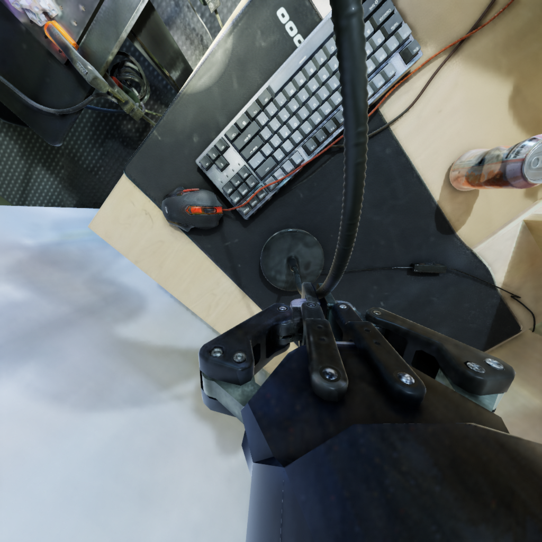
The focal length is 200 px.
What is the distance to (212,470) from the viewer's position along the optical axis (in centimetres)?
57.7

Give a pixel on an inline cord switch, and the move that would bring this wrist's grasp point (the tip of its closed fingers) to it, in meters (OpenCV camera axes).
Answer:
[428, 265], offset (0.272, -0.029, 0.222)

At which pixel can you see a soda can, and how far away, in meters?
(464,173), 0.328 meters

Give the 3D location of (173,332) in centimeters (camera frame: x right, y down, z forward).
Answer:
(-39.6, 25.1, 81.7)

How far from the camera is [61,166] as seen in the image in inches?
42.63

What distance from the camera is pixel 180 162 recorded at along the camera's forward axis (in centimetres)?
36.8

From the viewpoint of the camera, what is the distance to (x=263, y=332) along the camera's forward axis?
0.102 m

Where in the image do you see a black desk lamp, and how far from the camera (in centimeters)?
[353,178], 6.5 centimeters

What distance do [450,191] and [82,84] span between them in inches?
27.42

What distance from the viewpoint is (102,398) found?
514 mm

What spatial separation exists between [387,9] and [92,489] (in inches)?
38.02

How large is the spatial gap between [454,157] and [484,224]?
14.6 cm

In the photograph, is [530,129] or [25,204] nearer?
[530,129]

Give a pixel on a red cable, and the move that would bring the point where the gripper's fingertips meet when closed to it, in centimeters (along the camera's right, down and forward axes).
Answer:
(446,47), offset (23.1, -35.6, 13.4)

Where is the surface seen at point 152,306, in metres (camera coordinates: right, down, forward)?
(-0.491, 0.148, 0.832)

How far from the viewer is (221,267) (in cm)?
42.9

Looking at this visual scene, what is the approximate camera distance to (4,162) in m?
1.080

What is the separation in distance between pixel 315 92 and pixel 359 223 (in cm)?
22.7

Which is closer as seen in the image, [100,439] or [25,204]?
[100,439]

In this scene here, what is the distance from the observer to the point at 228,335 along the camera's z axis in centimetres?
9.2

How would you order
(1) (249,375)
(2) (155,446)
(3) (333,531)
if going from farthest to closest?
1. (2) (155,446)
2. (1) (249,375)
3. (3) (333,531)
